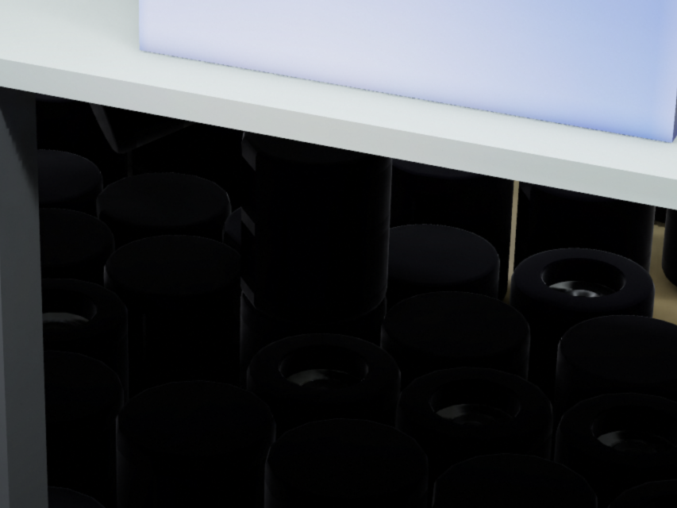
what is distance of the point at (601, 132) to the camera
I'd estimate 94cm.
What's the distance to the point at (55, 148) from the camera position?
Depth: 169cm.
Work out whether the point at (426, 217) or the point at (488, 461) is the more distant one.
That would be the point at (426, 217).
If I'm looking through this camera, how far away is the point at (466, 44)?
Its depth is about 94cm.
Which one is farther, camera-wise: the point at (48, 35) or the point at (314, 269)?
The point at (314, 269).
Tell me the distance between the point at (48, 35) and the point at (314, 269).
My estimate is 45cm.
